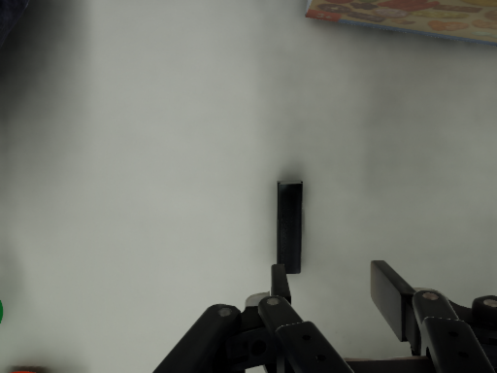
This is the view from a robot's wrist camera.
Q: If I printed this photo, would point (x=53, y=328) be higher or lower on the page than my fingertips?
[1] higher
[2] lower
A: 2
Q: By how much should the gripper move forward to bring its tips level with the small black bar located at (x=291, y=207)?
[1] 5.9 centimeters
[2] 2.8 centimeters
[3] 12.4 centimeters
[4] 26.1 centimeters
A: 1
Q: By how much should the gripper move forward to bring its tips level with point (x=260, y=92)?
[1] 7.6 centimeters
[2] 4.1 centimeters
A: 1
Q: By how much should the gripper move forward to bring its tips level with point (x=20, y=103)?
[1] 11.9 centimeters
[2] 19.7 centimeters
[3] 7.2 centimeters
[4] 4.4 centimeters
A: 3
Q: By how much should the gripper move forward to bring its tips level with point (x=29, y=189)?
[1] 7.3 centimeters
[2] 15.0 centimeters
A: 1
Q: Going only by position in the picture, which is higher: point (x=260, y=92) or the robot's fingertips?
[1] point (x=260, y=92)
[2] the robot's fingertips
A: 1
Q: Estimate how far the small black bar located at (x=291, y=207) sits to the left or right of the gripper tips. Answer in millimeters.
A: Left by 13 millimeters.
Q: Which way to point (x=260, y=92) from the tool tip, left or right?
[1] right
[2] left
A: 2
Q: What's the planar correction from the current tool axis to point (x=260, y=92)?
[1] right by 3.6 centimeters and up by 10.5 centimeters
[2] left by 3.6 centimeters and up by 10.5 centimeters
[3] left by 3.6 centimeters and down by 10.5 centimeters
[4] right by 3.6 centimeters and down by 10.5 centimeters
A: 2
